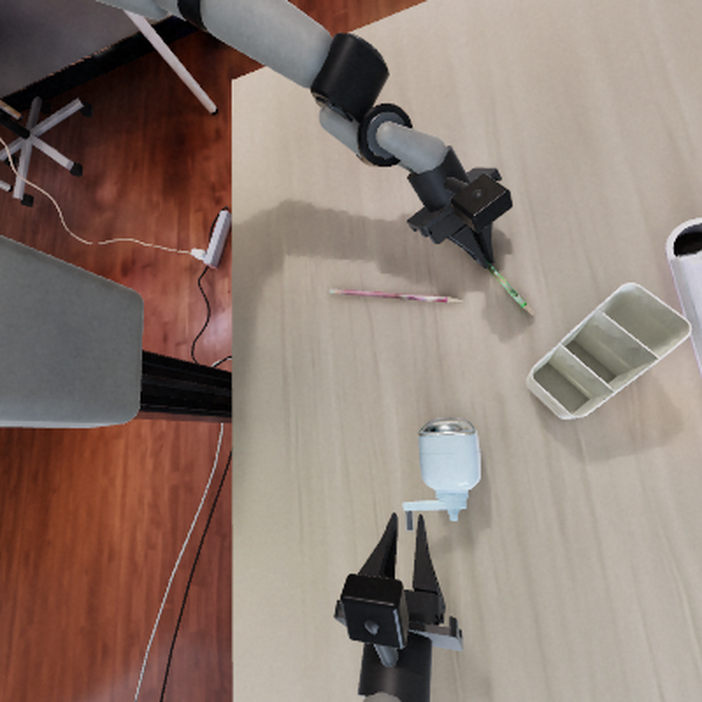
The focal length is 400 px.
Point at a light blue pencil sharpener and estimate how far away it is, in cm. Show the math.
Position in the image: (446, 476)
Edge pixels: (421, 472), (477, 483)
Size in the image = sqrt((477 - 421)^2 + (483 - 472)^2) = 57 px
Actual size: about 5.5 cm
Distance from the camera = focal length * actual size / size in the image = 400 * 5.5 / 57 = 38.6 cm
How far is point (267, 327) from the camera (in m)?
0.60
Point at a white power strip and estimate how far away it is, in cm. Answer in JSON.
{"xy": [213, 260], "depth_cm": 158.6}
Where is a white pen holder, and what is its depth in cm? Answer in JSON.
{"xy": [597, 367], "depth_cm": 44.5}
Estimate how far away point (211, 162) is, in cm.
175.6
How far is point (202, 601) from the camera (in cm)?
136.4
